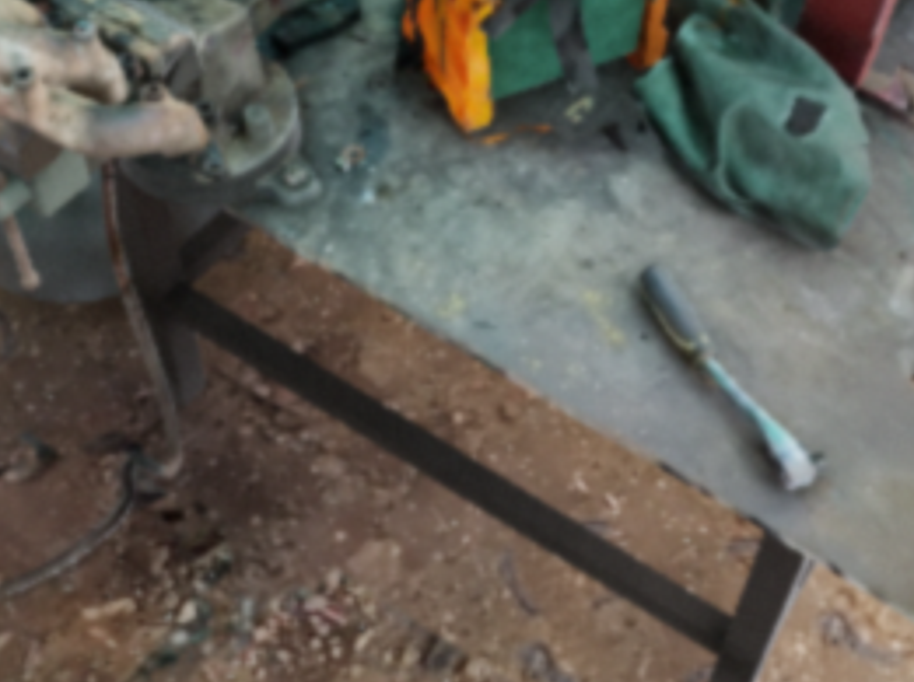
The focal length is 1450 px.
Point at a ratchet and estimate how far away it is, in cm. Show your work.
Pixel: (667, 292)
Endpoints: (638, 276), (812, 480)
Size in the image = sqrt((812 - 638)^2 + (480 - 276)^2) = 268 px
Real size: about 25.4 cm
Distance = focal length * real size / size in the image = 1450 * 25.4 / 268 = 137.4 cm
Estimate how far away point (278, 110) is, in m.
1.44
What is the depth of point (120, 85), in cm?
120.5
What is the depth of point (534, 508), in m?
1.82
